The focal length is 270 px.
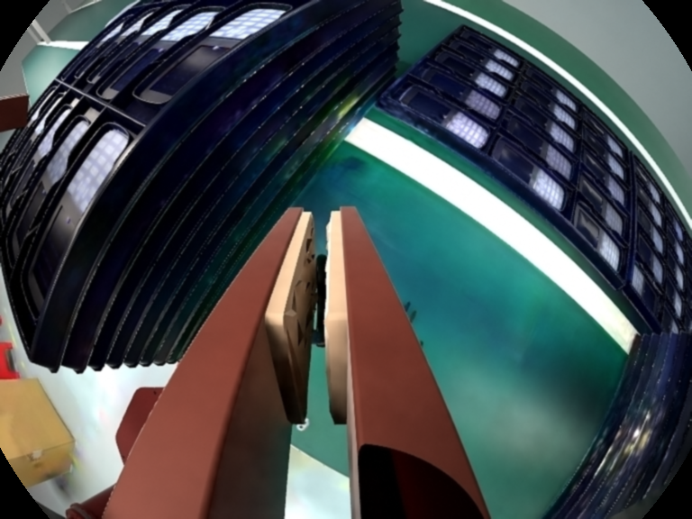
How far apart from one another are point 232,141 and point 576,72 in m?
0.775

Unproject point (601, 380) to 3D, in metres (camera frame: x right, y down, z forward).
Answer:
(0.341, 0.162, 0.221)

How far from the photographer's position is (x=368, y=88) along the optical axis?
10.27 inches

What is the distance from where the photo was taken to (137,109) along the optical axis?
11.5 cm

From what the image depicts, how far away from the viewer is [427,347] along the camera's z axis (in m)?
0.236

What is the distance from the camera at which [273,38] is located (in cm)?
12.0

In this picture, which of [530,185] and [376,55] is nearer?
[376,55]

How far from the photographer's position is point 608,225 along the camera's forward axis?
0.266 m

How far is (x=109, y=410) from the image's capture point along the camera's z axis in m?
0.850

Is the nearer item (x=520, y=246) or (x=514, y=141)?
(x=520, y=246)

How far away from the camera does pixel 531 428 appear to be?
0.695 feet

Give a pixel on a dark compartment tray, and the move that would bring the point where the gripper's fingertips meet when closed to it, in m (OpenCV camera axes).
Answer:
[71, 258], offset (-0.124, 0.001, 0.015)

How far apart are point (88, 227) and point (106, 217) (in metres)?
0.011

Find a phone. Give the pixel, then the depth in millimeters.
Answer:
[614,222], 270 millimeters

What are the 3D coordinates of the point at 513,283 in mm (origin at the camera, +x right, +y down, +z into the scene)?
(178, 25, 251)

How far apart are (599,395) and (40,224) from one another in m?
0.582

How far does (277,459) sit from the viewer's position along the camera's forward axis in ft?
0.082

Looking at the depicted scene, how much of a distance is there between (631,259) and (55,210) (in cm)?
63.9

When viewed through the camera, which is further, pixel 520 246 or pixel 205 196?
pixel 520 246
